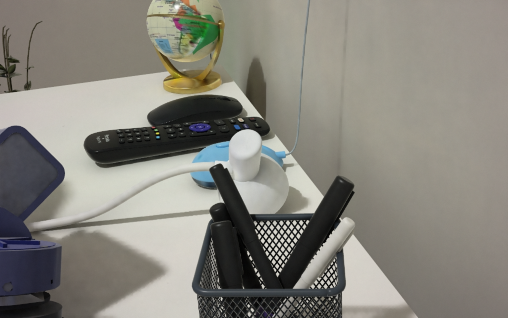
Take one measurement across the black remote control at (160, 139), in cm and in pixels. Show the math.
Real span ≈ 19.6 cm
Edges: (84, 150), (268, 124)
Span in the image = √((268 - 84)² + (150 - 124)²) = 186 px
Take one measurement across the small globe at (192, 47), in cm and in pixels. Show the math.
Real span ≈ 8.7 cm
Edges: (154, 47), (221, 47)
Span in the image = 221 - 154 = 67 px
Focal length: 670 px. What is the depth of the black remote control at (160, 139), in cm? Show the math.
Distance from the camera = focal length · real span / span in the image = 670 · 19.6 / 186 = 70.6 cm
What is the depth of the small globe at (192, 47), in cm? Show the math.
Distance from the camera = focal length · real span / span in the image = 670 · 8.7 / 67 = 87.0 cm
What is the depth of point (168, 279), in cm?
49.8
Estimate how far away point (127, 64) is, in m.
2.13
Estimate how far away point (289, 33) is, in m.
0.80
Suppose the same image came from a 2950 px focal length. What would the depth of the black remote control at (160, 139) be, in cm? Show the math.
Distance from the camera = focal length · real span / span in the image = 2950 · 19.6 / 186 = 310.9 cm
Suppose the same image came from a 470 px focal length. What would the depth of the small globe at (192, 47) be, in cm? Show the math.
Distance from the camera = focal length · real span / span in the image = 470 · 8.7 / 67 = 61.0 cm
